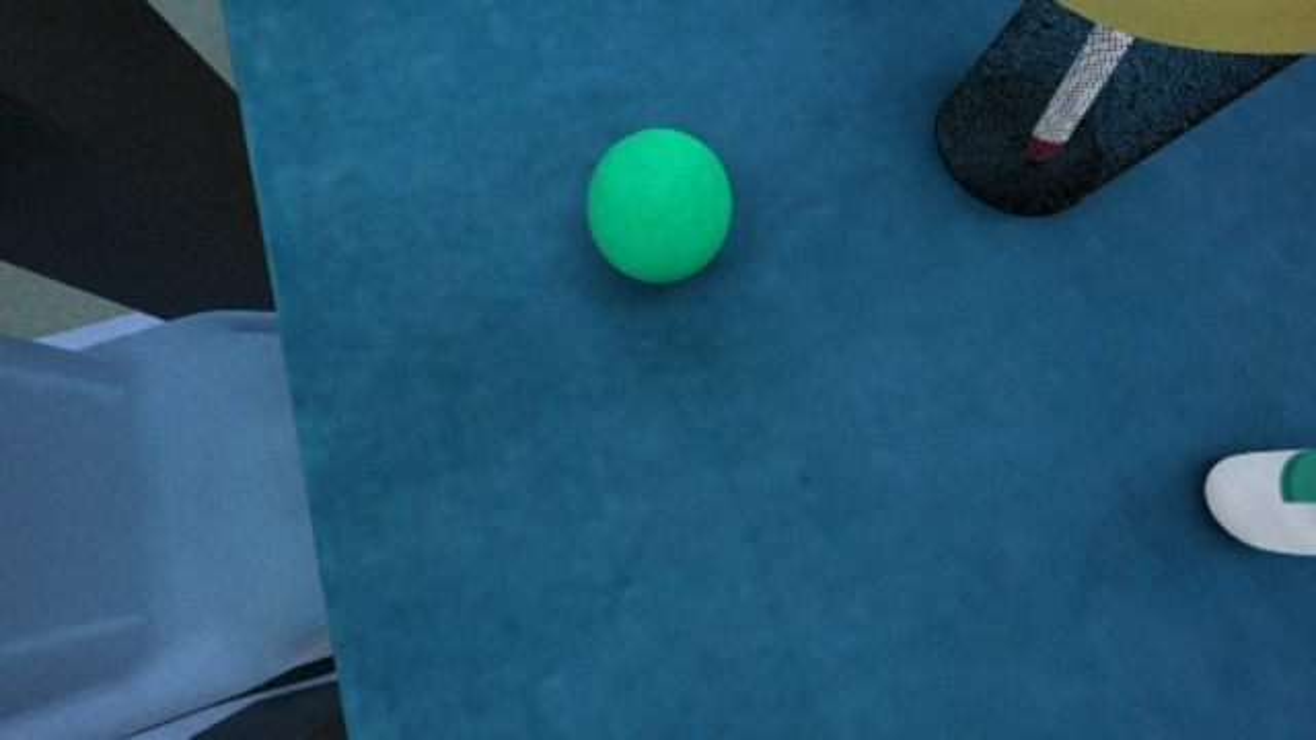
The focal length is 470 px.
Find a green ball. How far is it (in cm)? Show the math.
Position in the image: (663, 190)
Endpoints: (659, 130), (659, 281)
Size in pixels = 281 - 130 = 151 px
Actual size ≈ 5.1 cm
Depth = focal length × actual size / size in pixels = 470 × 5.1 / 151 = 15.9 cm
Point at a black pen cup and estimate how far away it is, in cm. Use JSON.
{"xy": [1064, 181], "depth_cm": 19.5}
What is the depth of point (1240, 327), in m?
0.210
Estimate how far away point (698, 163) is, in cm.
15.4
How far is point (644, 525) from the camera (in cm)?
17.4
